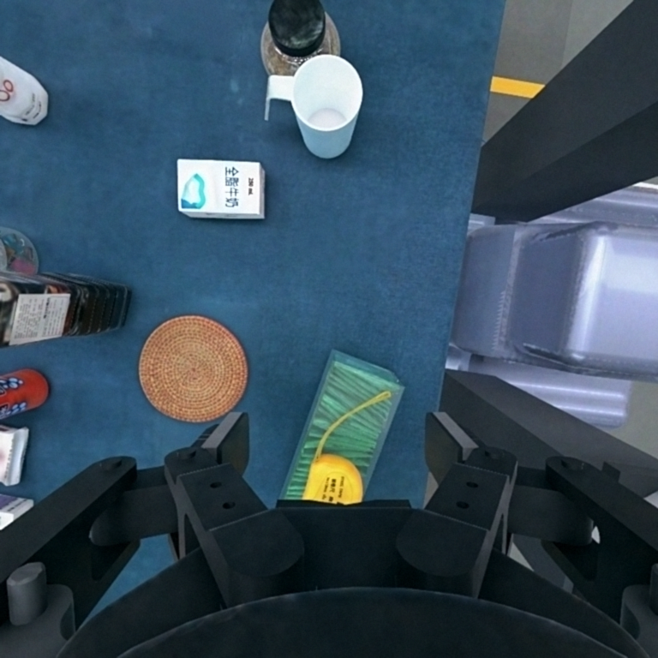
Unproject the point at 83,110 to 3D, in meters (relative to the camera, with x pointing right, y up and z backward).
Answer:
(-0.336, 0.299, -0.504)

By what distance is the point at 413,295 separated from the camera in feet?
1.729

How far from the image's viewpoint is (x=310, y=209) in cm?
51.6

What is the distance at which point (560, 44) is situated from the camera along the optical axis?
3.813 ft

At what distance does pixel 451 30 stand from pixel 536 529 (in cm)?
60.9

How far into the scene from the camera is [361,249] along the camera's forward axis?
0.521 m

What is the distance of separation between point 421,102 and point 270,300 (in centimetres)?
34.0

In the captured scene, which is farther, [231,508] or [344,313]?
[344,313]

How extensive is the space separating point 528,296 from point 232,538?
673mm

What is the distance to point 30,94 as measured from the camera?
0.473 meters

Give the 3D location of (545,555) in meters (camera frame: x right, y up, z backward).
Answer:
(0.236, -0.247, -0.402)

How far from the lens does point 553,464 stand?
100 millimetres

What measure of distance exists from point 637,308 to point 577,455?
237 millimetres

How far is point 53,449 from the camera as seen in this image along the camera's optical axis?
55.3cm

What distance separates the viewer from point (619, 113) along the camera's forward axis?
0.398m

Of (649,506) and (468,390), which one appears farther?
(468,390)

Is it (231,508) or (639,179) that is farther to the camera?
(639,179)
